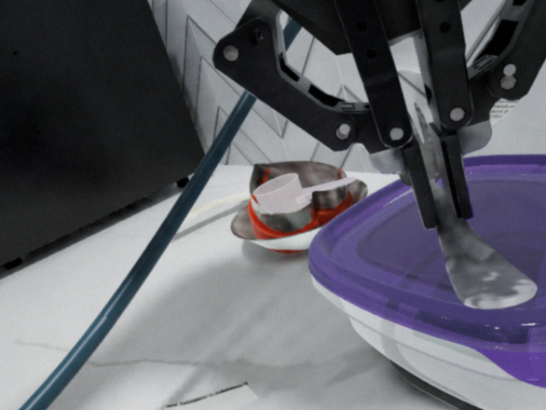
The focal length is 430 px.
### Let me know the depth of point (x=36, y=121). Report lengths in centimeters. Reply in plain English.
About 57 cm.

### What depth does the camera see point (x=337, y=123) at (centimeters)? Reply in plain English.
I'd estimate 15 cm.

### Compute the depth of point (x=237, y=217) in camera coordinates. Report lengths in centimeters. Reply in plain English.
42 cm or so.

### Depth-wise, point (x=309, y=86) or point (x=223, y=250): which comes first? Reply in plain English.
Pretty sure it's point (x=309, y=86).

